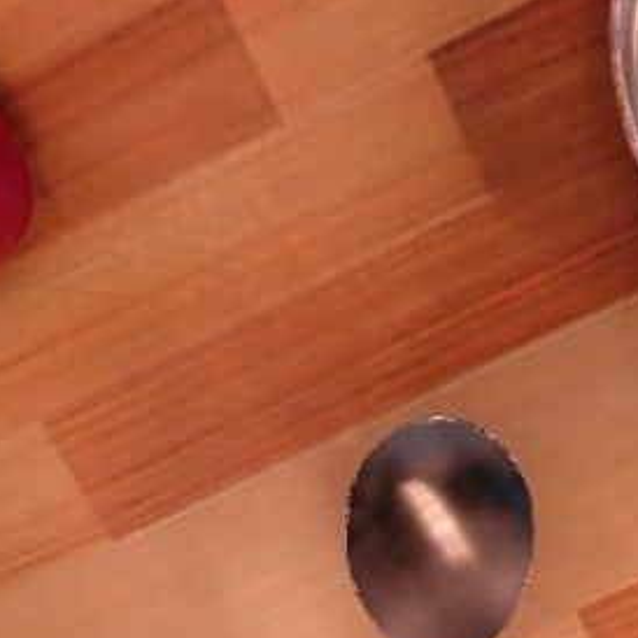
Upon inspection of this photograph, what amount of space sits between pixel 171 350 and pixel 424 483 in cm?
7.4

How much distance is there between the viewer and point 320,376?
0.714 feet

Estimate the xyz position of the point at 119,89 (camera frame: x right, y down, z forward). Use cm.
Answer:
(-3.7, -4.3, 21.3)

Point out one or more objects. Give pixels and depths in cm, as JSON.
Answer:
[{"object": "spoon", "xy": [455, 501], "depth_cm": 16.6}]

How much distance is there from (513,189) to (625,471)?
0.06 m

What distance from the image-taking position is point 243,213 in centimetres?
21.4

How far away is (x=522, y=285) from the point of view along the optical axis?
21.2 cm

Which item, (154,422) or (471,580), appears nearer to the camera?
(471,580)

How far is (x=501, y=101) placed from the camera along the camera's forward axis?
20.8cm

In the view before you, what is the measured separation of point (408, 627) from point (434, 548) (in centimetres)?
1.4

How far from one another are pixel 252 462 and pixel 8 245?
0.06m

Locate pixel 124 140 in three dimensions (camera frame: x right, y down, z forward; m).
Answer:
(-0.037, -0.033, 0.214)

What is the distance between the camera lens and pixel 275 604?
22.5cm

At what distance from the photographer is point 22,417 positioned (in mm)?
224

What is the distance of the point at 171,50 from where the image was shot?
211 mm

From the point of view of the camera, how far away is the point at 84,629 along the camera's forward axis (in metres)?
0.23
